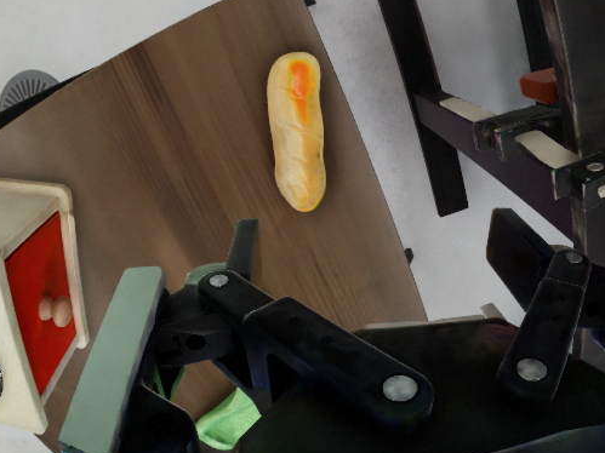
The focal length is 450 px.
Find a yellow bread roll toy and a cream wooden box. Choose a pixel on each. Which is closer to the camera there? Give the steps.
Yellow bread roll toy: pixel (286, 92), depth ≈ 25.9 cm
Cream wooden box: pixel (3, 268), depth ≈ 20.7 cm
Depths: 20.7 < 25.9
Closer to the camera: cream wooden box
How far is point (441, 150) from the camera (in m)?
1.010
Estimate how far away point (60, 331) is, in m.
0.302
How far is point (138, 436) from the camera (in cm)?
6.5
